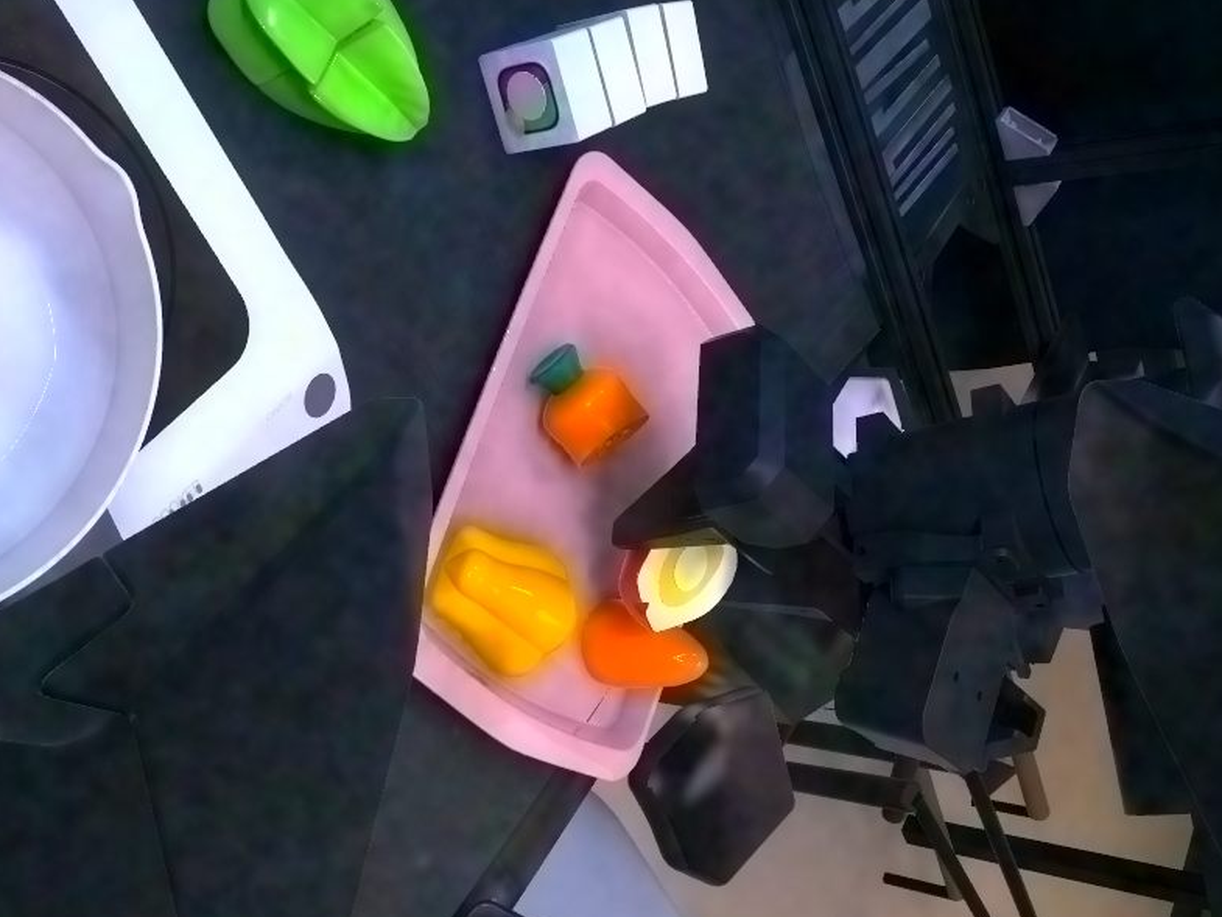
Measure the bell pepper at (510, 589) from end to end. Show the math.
Physical size: about 4.5 cm
Endpoints: (481, 661), (528, 545)
Size in the image = sqrt((528 - 481)^2 + (661 - 545)^2) = 125 px
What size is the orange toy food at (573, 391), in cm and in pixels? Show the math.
Physical size: about 4.4 cm
Endpoints: (546, 357), (617, 446)
Size in the image = sqrt((617 - 546)^2 + (446 - 357)^2) = 114 px
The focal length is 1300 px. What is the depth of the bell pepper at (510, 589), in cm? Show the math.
Distance = focal length * physical size / size in the image = 1300 * 4.5 / 125 = 46.8 cm
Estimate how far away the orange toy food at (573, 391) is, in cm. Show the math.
Distance = focal length * physical size / size in the image = 1300 * 4.4 / 114 = 50.2 cm
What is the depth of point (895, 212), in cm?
69.9
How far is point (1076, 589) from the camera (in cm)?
79.1
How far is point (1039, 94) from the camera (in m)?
0.84
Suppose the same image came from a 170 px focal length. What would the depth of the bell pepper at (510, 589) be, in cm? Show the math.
Distance = focal length * physical size / size in the image = 170 * 4.5 / 125 = 6.1 cm
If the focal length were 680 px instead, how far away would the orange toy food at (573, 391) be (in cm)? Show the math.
Distance = focal length * physical size / size in the image = 680 * 4.4 / 114 = 26.2 cm
